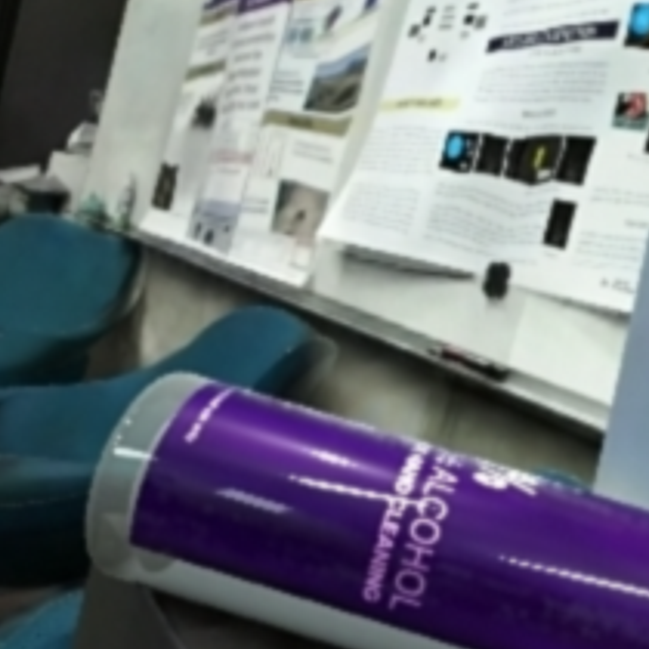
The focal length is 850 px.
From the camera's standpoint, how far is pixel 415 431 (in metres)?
1.471

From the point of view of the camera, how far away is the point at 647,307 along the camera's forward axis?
253mm

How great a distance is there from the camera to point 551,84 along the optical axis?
4.148 feet

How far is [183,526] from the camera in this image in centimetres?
17.5

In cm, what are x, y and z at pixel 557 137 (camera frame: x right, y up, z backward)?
(35.1, 28.0, -124.5)

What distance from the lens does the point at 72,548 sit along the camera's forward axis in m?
1.198

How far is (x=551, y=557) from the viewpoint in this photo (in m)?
0.158

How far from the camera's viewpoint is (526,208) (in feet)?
4.217

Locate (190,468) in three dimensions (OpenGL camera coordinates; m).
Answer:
(-0.025, -0.029, -0.177)

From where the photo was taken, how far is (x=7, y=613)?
1.245 meters

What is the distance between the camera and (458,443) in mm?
1357
